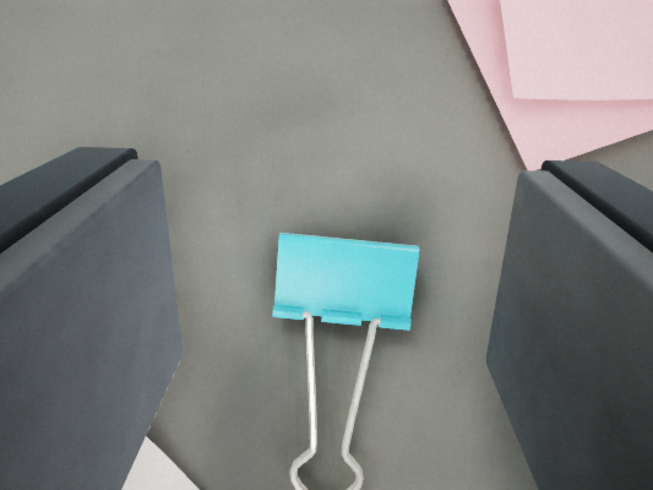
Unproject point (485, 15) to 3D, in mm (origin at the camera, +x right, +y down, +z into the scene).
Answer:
(33, -48, 107)

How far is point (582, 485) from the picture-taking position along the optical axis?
41 mm

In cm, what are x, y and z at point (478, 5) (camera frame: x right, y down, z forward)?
(3.2, -5.0, 10.8)

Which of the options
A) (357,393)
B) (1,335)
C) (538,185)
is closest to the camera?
(1,335)

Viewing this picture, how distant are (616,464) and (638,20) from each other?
10.2 cm

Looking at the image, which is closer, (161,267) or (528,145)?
(161,267)

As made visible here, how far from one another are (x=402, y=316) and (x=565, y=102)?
55mm

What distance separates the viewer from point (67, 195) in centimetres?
4.5

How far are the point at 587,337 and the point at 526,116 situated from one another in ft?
0.236

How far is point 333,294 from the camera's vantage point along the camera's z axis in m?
0.091

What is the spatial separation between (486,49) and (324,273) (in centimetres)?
5.8

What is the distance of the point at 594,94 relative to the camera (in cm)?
10.1

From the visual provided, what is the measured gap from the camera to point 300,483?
0.089 m

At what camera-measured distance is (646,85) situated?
10.2 cm

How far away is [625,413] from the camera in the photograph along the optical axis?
36 millimetres

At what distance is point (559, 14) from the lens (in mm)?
104

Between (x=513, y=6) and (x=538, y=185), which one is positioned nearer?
(x=538, y=185)
